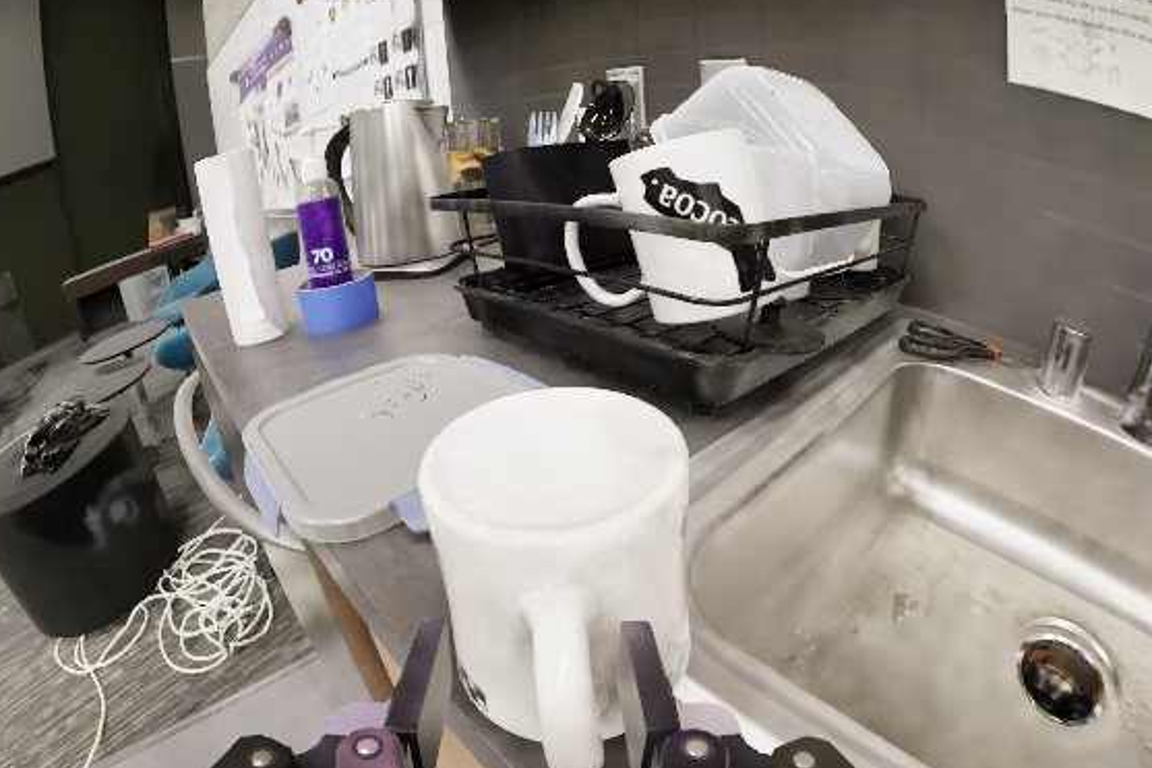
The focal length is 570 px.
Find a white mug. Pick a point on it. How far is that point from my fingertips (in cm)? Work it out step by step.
Where the fingertips would meet: pixel (534, 648), depth ≈ 13.4 cm
White mug: pixel (551, 468), depth ≈ 15.2 cm
Ahead = object depth - fingertip depth = 15.2 - 13.4 = 1.8 cm
Right of the fingertips ≈ 0.4 cm
Down from the fingertips ≈ -4.4 cm
Distance = sqrt(ahead^2 + right^2 + down^2) = sqrt(1.8^2 + 0.4^2 + (-4.4)^2) = 4.8 cm
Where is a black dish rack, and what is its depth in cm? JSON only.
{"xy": [726, 232], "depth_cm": 24.7}
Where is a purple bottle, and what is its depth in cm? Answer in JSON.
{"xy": [329, 222], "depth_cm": 50.3}
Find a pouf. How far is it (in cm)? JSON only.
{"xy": [110, 559], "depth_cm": 126.1}
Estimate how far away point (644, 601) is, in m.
0.142
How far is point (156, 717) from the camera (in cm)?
105.1
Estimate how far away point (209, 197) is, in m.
0.464
